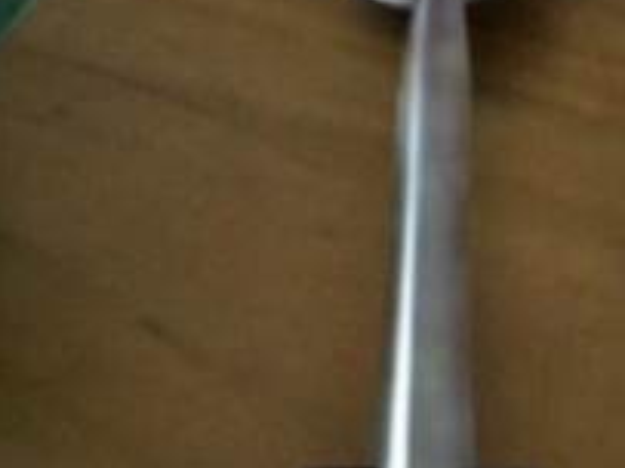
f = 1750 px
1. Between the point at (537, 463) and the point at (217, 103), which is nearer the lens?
The point at (537, 463)
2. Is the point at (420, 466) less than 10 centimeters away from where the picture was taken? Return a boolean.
False
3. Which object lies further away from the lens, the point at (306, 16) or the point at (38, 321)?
The point at (306, 16)
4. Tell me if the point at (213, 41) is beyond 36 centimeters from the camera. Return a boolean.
False
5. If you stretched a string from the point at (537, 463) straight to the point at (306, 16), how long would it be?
8.3 centimeters
